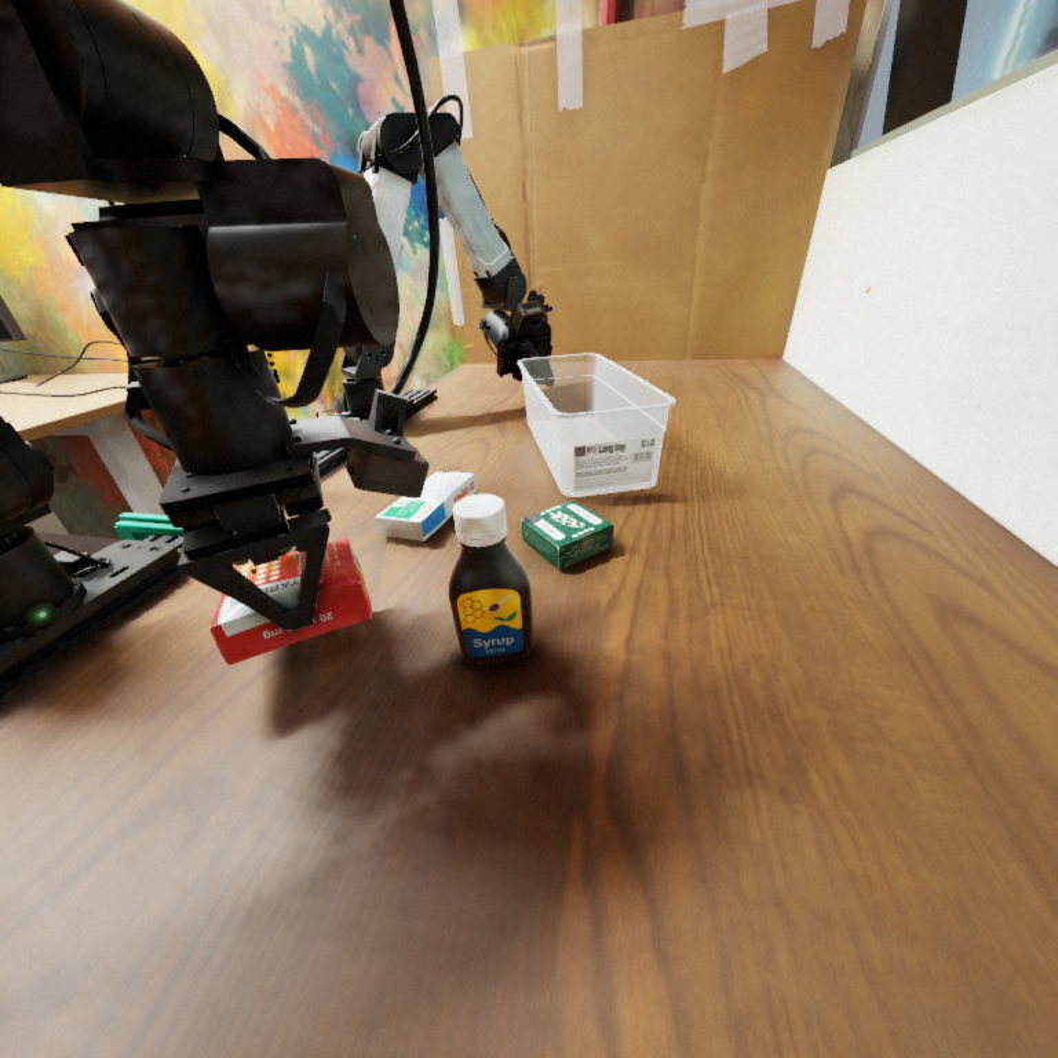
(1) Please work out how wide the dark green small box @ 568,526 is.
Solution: 2.7 inches
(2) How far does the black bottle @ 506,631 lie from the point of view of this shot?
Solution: 11.2 inches
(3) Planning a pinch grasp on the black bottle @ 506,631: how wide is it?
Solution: 2.0 inches
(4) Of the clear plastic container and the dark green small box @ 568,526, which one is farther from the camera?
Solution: the clear plastic container
